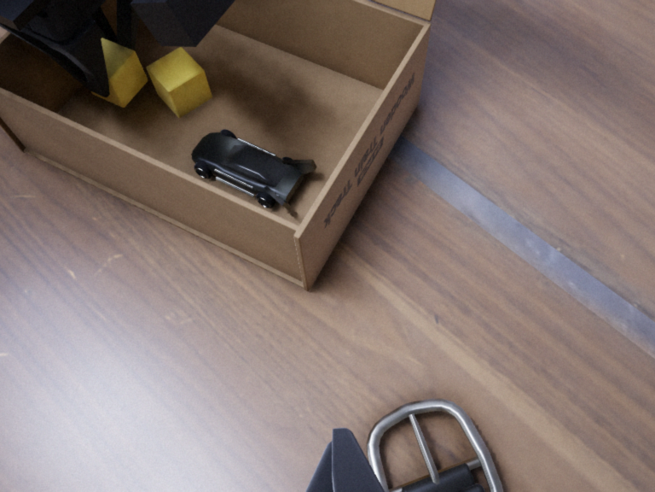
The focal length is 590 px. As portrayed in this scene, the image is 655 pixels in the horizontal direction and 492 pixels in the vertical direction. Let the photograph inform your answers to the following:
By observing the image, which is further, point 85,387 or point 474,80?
point 474,80

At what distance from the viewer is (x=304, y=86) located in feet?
1.253

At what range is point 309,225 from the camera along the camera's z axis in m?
0.269

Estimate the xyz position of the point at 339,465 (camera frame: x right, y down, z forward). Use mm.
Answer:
(2, 33, 88)

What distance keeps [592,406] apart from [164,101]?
1.004 feet

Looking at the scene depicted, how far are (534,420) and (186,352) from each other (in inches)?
7.10

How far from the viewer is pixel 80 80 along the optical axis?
0.354 meters

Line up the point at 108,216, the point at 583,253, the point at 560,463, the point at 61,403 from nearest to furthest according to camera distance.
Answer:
the point at 560,463, the point at 61,403, the point at 583,253, the point at 108,216

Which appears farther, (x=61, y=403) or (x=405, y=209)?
(x=405, y=209)

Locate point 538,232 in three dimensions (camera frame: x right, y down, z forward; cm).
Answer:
(12.1, -0.8, 33.3)

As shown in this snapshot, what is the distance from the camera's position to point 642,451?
0.279m

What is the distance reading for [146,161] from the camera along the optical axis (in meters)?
0.285

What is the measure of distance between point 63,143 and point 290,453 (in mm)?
205

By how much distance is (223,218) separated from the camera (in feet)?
0.978

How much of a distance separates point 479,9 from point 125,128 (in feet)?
0.836

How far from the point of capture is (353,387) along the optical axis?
29.8 centimetres

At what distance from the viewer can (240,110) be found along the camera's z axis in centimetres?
37.5

